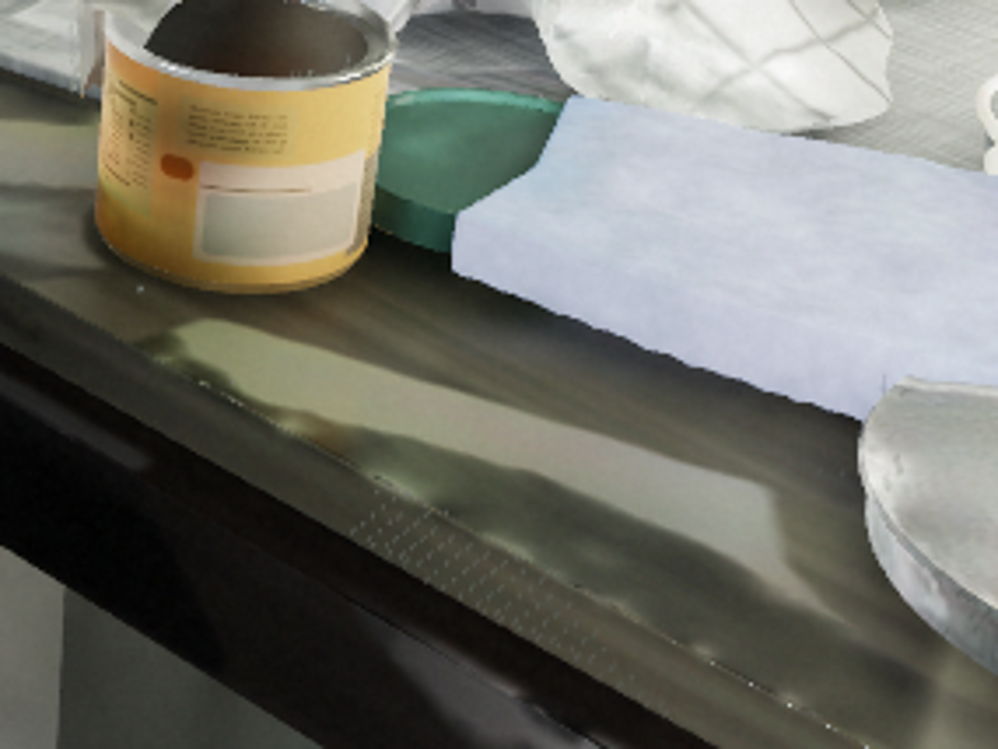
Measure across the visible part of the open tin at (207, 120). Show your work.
True span ≈ 8.0 cm
Edge pixels: (101, 105), (378, 145)
Span in pixels = √((378 - 101)² + (145 - 105)²) = 280 px
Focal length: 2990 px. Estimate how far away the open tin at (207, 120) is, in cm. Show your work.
Depth = focal length · true span / span in pixels = 2990 · 8.0 / 280 = 85.4 cm
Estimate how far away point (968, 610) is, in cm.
70.9
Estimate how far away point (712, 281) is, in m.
0.827
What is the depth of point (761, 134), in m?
0.937
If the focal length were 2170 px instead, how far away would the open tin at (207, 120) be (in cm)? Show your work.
Depth = focal length · true span / span in pixels = 2170 · 8.0 / 280 = 62.0 cm
